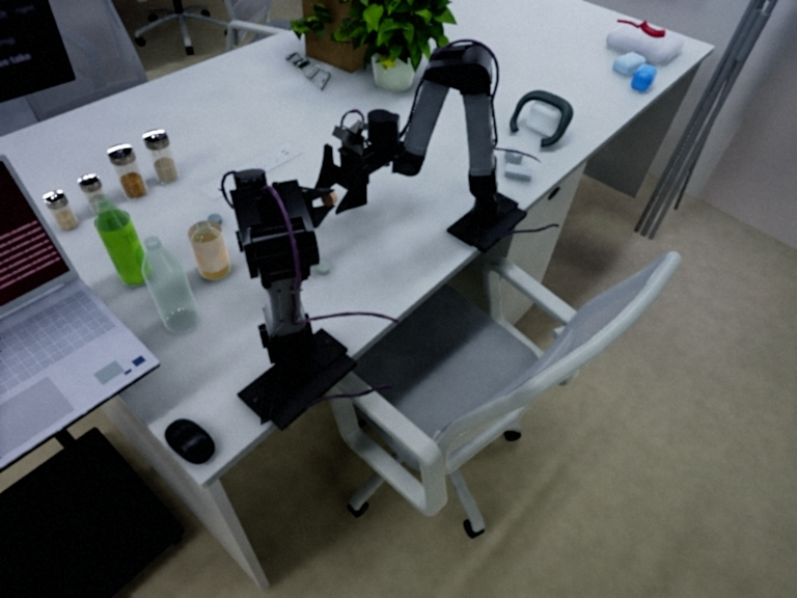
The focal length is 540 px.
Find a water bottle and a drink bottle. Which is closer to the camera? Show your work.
Water bottle: pixel (158, 275), depth ≈ 93.9 cm
Drink bottle: pixel (200, 238), depth ≈ 108.3 cm
Depths: 93.9 < 108.3
Answer: water bottle
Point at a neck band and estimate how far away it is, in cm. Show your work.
Position in the image: (544, 112)
Endpoints: (516, 104), (566, 130)
Apparent size = √((566 − 516)² + (130 − 104)²) = 56 px
True size ≈ 16.7 cm
Depth = focal length × true size / apparent size = 540 × 16.7 / 56 = 161.0 cm
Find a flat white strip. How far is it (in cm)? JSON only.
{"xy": [291, 150], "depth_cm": 148.6}
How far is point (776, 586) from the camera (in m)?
1.523
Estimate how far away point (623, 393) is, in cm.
191.6
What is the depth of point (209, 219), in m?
1.259
